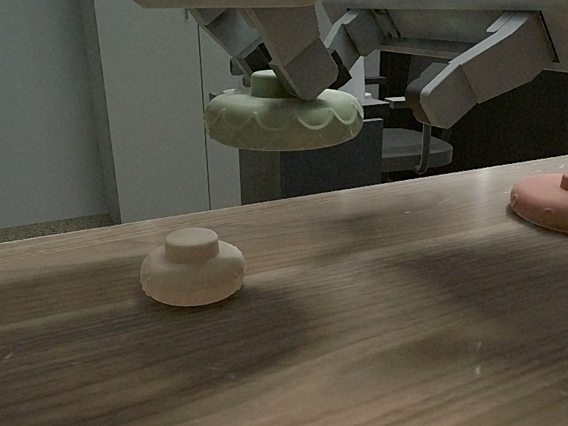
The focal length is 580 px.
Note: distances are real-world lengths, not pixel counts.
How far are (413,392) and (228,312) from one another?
9.4cm

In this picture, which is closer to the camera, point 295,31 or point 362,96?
point 295,31

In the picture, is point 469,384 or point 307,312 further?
point 307,312

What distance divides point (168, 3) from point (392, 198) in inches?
9.04

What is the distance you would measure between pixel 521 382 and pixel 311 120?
124 millimetres

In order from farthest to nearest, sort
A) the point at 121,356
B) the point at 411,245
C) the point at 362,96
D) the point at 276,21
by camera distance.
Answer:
the point at 362,96, the point at 411,245, the point at 121,356, the point at 276,21

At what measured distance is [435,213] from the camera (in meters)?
0.39

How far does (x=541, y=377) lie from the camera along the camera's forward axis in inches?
8.46

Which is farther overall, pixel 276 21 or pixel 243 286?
pixel 243 286

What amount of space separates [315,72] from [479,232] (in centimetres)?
18.6

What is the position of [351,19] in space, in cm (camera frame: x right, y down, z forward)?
(3.5, -10.0, 29.9)

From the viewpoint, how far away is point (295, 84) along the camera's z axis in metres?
0.21

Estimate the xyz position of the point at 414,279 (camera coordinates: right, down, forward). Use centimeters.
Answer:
(6.7, 3.4, 29.3)

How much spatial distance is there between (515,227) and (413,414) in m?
0.20

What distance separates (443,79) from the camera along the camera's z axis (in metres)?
0.21

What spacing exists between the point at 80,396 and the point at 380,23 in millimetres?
227

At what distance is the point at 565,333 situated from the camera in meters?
0.24

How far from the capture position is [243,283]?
28.2 cm

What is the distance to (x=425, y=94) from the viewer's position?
0.684 ft

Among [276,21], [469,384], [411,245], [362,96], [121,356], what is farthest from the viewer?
[362,96]

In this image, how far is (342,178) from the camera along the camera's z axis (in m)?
0.71

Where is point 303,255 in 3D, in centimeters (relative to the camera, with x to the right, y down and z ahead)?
(1.1, 2.4, 32.3)

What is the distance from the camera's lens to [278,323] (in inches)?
10.02
